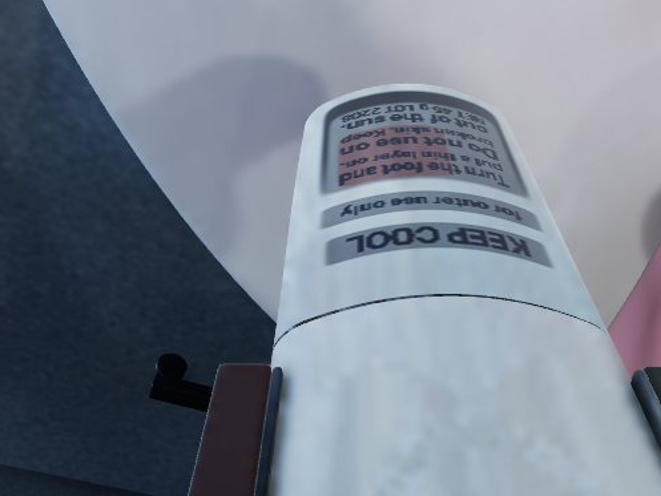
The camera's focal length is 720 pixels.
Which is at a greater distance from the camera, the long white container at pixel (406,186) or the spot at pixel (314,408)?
The long white container at pixel (406,186), I'd say.
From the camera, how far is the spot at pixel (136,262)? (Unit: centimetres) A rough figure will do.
The spot at pixel (136,262) sits about 157cm away.
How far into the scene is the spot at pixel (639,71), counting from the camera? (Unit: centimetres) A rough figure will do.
Around 24cm.
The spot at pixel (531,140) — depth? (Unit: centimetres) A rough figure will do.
25cm from the camera.
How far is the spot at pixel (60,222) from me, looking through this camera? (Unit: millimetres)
It's about 1513mm away.
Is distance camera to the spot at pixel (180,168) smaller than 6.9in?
no
